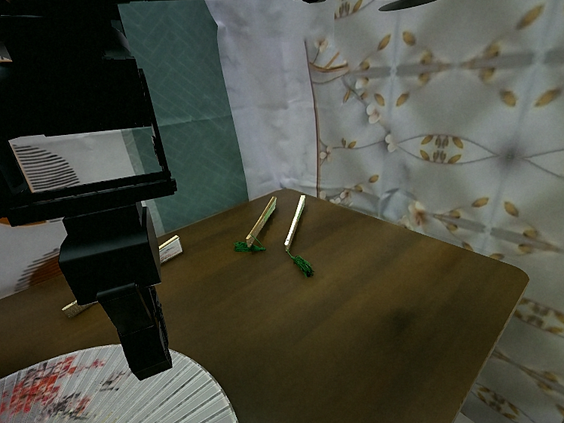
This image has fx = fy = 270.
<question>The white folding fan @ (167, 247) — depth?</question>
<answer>Estimated at 52.8 centimetres.</answer>
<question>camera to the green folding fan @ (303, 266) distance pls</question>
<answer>Maybe 46.6 centimetres.</answer>
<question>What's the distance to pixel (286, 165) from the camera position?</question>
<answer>Roughly 82.4 centimetres from the viewpoint.</answer>
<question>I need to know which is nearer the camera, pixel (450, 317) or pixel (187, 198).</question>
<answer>Pixel (450, 317), I think.</answer>
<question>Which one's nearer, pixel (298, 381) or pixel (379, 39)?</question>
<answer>It looks like pixel (298, 381) is nearer.</answer>
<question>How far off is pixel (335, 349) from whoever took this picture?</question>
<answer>It's 33.2 centimetres away.</answer>
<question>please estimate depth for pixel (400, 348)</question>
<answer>About 32.5 centimetres from the camera.</answer>
